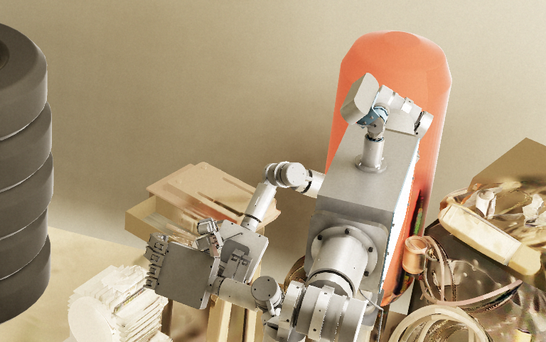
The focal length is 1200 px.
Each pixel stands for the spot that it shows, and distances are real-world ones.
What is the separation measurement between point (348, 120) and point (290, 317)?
447 mm

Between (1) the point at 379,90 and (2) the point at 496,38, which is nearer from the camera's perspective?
(1) the point at 379,90

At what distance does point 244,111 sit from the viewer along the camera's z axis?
15.821ft

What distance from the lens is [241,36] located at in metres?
4.657

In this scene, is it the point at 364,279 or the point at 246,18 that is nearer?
the point at 364,279

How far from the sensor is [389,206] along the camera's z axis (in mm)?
2482

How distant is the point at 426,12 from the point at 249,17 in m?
0.686

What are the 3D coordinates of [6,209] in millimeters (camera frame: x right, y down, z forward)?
(-994, 144, 4476)

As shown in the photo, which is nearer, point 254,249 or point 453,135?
point 254,249

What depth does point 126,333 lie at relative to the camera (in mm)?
2934

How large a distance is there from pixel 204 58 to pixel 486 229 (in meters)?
1.446

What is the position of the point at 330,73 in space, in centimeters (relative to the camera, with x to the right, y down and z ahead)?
(22.3, -37.4, 463.4)

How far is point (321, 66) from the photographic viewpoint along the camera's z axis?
15.187ft

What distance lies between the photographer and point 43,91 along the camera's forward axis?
4483 millimetres

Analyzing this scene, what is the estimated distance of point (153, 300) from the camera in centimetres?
298.4

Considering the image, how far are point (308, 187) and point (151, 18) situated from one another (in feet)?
6.129

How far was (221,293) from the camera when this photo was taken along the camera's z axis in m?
2.675
